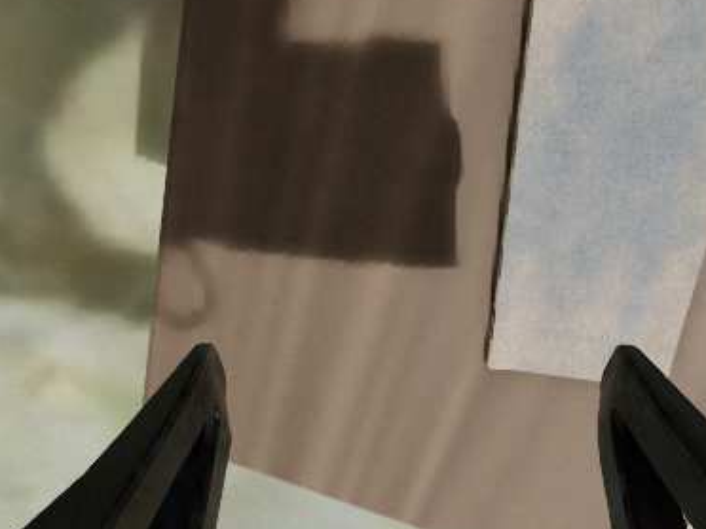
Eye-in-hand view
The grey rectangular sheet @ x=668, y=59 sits 11.6 cm from the gripper's fingertips.
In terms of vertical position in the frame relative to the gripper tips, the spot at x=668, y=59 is further up.
